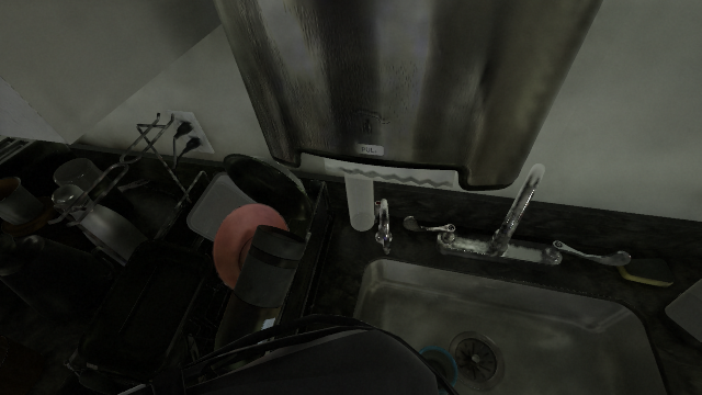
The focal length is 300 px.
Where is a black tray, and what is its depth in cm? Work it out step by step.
Position in the image: (153, 280)
Edge pixels: (109, 290), (185, 326)
Apparent size = sqrt((185 - 109)^2 + (326 - 290)^2) = 84 px
True size: about 13.7 cm
Depth = focal length * true size / apparent size = 300 * 13.7 / 84 = 48.9 cm
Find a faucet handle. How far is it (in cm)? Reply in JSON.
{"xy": [410, 222], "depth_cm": 62.6}
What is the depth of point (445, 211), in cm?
69.4
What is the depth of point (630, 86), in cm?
42.6
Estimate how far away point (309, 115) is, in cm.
34.3
